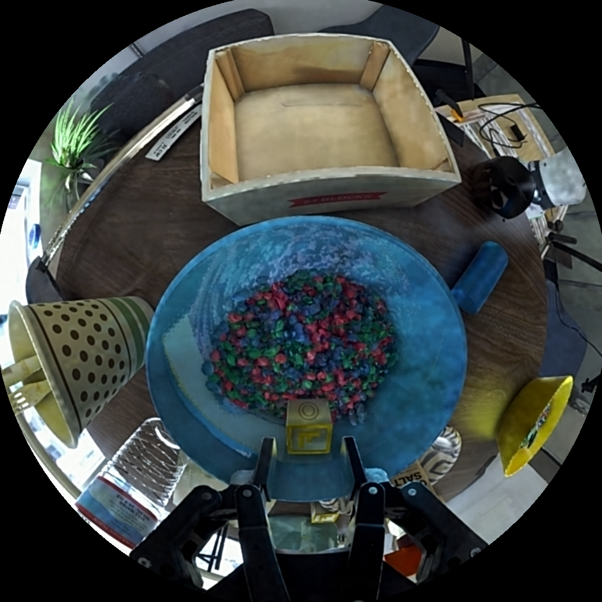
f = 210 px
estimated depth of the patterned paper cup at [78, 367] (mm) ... 59
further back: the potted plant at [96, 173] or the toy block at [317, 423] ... potted plant
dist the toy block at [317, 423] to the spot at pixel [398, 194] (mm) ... 149
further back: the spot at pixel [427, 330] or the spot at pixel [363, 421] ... spot at pixel [363, 421]
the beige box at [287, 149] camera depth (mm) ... 126
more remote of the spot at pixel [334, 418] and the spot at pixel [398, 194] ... spot at pixel [334, 418]
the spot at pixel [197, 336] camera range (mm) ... 112
